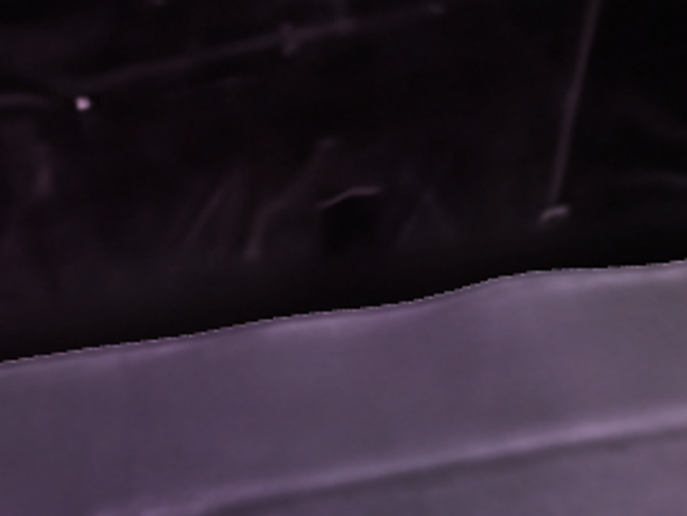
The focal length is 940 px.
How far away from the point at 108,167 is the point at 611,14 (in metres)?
0.467

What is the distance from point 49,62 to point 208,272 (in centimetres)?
27.2

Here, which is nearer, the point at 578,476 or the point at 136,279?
the point at 578,476

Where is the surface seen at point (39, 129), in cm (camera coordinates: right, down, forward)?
(-22.7, -9.6, 69.5)

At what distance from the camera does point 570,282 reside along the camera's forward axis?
313 mm

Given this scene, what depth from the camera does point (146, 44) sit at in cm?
68.1

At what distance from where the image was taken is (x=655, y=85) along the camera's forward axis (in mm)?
924

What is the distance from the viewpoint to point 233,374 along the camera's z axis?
0.941 feet

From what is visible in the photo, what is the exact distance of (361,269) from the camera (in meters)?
0.966

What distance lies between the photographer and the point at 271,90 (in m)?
0.761

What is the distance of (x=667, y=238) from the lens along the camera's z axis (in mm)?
1071

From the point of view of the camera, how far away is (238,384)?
0.933 feet

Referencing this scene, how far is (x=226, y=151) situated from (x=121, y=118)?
0.099m

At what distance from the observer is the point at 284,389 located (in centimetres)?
28.3

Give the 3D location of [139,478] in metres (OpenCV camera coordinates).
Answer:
(-0.058, 0.062, 0.263)

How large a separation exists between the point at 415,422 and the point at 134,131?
0.509 meters

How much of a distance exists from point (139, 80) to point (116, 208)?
12.4 cm

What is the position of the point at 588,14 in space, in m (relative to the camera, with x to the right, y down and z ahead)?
(0.219, -0.218, 0.852)

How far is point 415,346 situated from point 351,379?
0.080 ft

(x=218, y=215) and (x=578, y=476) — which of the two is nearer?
(x=578, y=476)

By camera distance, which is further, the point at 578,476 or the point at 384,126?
the point at 384,126
